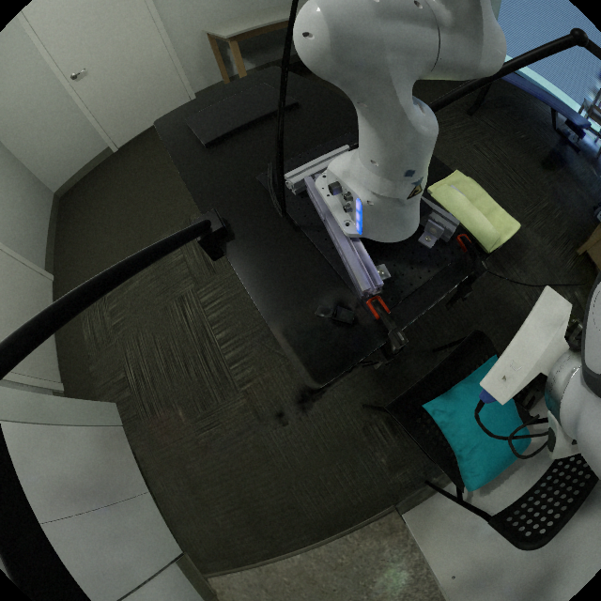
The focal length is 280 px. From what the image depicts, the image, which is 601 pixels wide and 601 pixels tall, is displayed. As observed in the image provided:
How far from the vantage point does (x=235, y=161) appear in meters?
0.69

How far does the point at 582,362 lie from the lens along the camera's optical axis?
0.13m

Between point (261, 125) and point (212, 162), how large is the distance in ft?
0.68

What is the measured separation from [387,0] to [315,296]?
46.6cm

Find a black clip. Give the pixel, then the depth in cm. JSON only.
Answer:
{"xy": [341, 315], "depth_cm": 48.9}

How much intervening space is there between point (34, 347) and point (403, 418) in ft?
2.55

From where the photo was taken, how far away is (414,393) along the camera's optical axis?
27.77 inches

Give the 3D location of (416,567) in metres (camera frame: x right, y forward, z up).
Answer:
(0.536, 0.774, -1.234)

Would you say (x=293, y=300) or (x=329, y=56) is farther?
(x=293, y=300)

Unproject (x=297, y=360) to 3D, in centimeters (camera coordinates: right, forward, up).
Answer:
(-0.6, 47.8, -10.4)

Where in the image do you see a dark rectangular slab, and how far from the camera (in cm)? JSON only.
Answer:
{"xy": [249, 110], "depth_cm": 76.0}

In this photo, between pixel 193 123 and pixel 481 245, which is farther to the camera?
pixel 193 123

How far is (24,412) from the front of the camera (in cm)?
63.0

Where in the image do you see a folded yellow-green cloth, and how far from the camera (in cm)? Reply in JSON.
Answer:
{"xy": [448, 192], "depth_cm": 53.7}

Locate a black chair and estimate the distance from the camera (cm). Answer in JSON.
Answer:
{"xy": [425, 392], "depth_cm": 69.2}

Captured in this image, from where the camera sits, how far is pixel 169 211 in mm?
1649

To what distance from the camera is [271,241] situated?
0.57 metres

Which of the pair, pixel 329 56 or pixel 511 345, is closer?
pixel 329 56

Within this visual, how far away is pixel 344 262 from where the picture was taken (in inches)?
20.13

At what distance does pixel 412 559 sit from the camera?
0.80 m

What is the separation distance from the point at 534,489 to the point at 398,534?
2.583ft
